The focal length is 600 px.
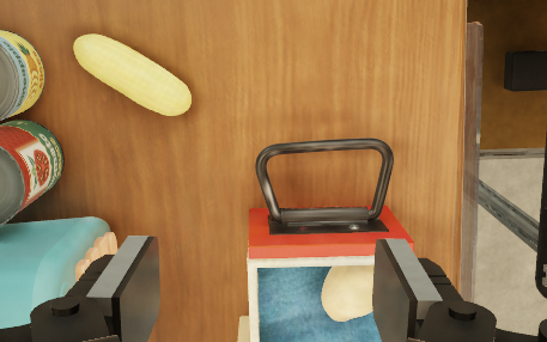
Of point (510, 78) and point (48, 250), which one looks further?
point (510, 78)

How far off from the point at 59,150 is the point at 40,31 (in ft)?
0.29

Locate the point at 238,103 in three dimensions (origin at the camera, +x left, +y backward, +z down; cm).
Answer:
(2.7, -46.4, -5.2)

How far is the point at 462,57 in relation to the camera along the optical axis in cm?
46.0

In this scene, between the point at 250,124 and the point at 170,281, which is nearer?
the point at 250,124

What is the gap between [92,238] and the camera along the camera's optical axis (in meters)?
0.43

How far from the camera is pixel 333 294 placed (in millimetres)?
424

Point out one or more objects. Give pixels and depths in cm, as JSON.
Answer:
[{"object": "yellow corn", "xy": [143, 81], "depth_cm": 42.7}, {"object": "red fronted drawer", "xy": [363, 224], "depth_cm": 43.5}]

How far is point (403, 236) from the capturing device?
41.5cm

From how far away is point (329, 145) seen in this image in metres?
0.43

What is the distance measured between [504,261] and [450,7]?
88.4 cm

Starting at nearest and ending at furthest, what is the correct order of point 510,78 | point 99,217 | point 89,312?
point 89,312
point 99,217
point 510,78

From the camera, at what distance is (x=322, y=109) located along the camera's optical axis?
466 mm

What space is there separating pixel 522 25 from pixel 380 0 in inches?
23.21

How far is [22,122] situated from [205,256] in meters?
0.17

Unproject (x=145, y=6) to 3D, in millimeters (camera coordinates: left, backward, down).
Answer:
(95, -446, -122)

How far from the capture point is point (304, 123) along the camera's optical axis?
469mm

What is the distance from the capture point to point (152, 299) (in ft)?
0.49
